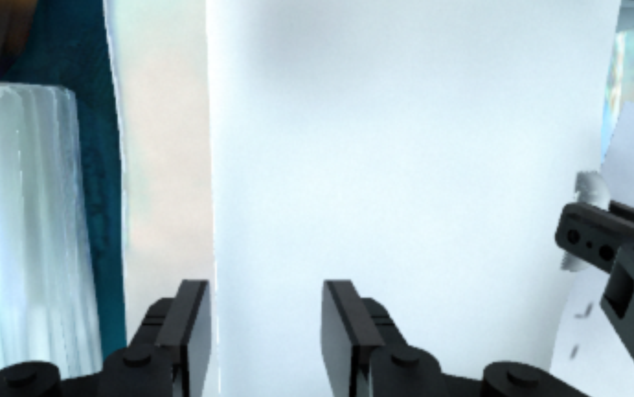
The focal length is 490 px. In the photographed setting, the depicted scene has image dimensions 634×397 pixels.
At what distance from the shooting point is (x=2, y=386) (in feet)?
0.239

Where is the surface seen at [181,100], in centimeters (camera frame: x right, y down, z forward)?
(-5.4, -3.8, 19.2)

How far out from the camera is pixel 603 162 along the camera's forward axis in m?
0.259

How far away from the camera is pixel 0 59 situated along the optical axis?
29.2cm

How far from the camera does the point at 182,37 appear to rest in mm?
188

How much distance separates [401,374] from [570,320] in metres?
0.229

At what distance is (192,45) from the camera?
189mm

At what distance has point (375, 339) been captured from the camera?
0.322 ft

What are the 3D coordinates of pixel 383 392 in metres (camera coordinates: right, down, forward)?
(0.010, 0.031, 0.079)

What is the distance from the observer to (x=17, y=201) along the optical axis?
8.71 inches

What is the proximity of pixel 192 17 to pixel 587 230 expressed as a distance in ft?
0.595

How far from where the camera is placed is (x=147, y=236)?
0.655 feet

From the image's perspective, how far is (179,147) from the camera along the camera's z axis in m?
0.196

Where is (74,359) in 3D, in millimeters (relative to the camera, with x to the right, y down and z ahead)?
(-160, 106, 302)
